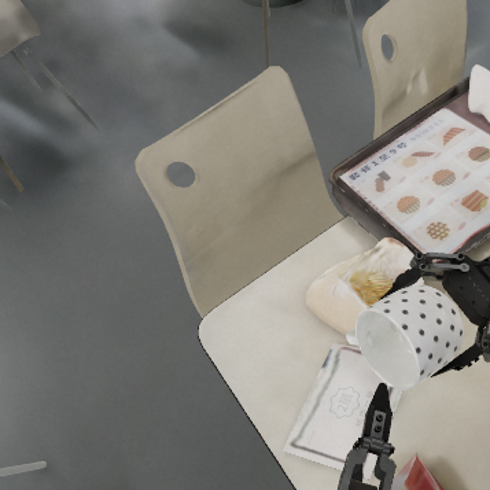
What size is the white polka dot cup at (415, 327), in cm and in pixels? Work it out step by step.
Actual size ~ 11.3 cm
Edge pixels: (370, 366), (449, 299)
Apparent size = sqrt((449 - 370)**2 + (366 - 299)**2) = 104 px
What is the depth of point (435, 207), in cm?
99.5
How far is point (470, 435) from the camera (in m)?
0.777
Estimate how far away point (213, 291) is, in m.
1.292
